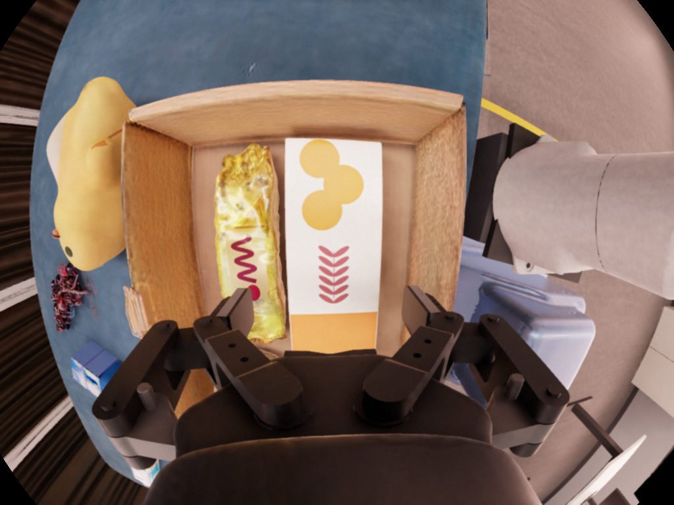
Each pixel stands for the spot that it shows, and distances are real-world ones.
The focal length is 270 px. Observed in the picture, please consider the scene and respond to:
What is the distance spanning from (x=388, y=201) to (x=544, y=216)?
162 millimetres

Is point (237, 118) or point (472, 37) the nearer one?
point (237, 118)

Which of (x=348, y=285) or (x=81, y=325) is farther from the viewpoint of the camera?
(x=81, y=325)

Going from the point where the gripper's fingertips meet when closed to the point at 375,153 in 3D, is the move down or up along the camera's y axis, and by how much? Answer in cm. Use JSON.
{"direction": "up", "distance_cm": 11.0}

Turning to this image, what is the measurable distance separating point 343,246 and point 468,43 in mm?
295

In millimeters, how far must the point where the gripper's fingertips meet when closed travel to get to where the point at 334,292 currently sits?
88

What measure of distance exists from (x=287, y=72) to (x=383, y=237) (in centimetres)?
20.9

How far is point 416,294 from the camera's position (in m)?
0.131

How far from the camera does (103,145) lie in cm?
16.3

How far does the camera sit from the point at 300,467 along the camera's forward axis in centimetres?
2.2

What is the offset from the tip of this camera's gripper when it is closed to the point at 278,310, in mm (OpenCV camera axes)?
(-51, 29, 100)

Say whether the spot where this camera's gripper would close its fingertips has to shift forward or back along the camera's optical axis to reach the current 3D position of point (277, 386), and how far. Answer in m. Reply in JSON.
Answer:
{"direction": "back", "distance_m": 0.096}

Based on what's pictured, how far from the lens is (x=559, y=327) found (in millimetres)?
300

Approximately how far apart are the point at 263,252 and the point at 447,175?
0.168 metres

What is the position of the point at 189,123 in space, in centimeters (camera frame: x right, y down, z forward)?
(-12.2, -10.7, 18.2)

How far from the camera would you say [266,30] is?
22.9 cm

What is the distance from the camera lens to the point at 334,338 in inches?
9.90

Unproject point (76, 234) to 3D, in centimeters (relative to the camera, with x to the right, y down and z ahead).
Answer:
(-26.2, -1.8, 18.1)

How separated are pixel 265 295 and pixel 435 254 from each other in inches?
6.19

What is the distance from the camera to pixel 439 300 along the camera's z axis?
211mm

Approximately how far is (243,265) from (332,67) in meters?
0.225

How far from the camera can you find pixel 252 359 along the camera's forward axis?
0.232 feet

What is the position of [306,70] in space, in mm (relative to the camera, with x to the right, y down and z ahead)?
(-33, -196, 243)

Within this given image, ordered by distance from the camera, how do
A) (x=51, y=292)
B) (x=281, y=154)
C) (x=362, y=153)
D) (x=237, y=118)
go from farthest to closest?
(x=51, y=292) → (x=281, y=154) → (x=362, y=153) → (x=237, y=118)

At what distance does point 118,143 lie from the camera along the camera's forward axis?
19.2cm

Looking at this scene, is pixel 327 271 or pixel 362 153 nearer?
pixel 362 153

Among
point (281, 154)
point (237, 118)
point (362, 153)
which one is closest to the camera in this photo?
point (237, 118)
